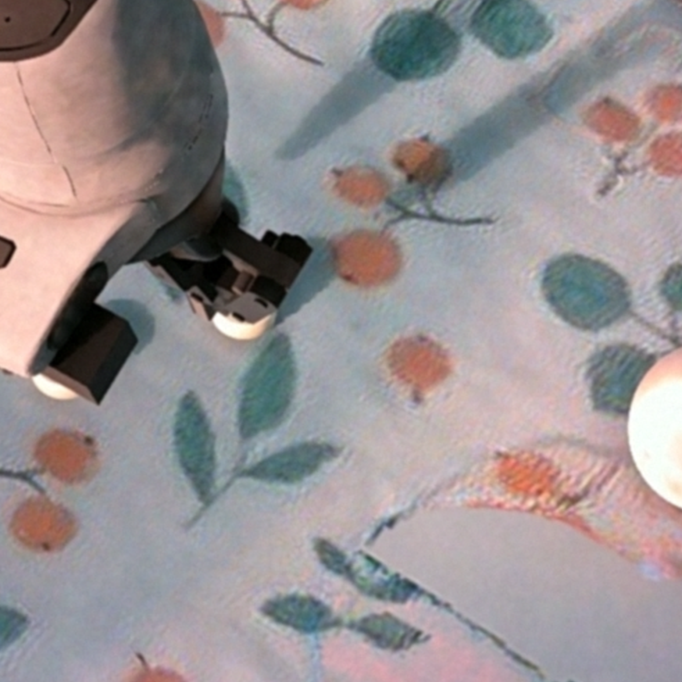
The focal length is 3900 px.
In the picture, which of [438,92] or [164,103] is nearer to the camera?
[164,103]

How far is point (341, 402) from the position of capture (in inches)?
56.62

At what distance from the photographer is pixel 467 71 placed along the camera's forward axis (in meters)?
1.515

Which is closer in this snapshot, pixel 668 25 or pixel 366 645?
pixel 366 645

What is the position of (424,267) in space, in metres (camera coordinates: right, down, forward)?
(0.031, -0.028, 1.470)

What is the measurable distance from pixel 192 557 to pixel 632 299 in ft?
0.654

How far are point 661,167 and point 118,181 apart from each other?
0.361 meters

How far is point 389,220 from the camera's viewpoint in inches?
58.23

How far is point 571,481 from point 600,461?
0.014 m

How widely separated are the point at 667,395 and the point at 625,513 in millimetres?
58

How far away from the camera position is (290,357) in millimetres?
1446

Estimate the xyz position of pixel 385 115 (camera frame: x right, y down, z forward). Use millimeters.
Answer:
(17, -87, 1502)

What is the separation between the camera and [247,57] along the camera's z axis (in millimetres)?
1510

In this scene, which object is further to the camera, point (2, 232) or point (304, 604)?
point (304, 604)

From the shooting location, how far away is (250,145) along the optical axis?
4.889ft

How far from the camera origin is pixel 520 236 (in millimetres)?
1479

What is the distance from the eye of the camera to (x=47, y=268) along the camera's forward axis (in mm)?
1215

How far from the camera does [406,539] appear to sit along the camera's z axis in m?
1.412

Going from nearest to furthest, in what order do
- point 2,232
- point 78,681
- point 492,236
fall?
1. point 2,232
2. point 78,681
3. point 492,236

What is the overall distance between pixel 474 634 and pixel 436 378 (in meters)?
0.105

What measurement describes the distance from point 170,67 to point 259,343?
310 mm

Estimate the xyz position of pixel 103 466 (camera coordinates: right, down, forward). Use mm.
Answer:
(-86, 45, 1418)

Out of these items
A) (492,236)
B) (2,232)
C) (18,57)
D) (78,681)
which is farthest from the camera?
(492,236)
